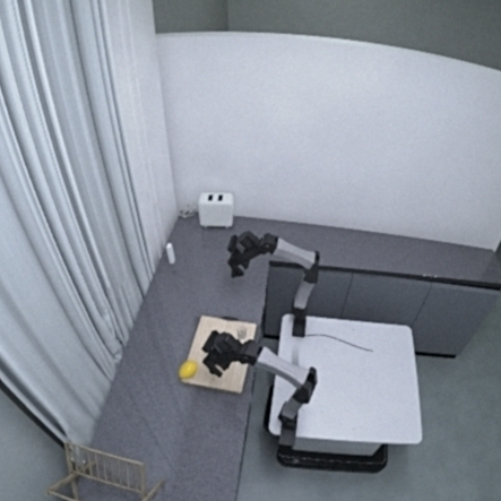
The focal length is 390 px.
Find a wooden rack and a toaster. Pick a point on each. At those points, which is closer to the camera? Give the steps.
Wooden rack: pixel (145, 499), depth ≈ 117.4 cm
Toaster: pixel (214, 204), depth ≈ 232.4 cm
Comparison: 117.4 < 232.4
Closer: wooden rack
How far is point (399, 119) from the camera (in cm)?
185.0
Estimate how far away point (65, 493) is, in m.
1.471
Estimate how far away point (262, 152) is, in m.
2.169
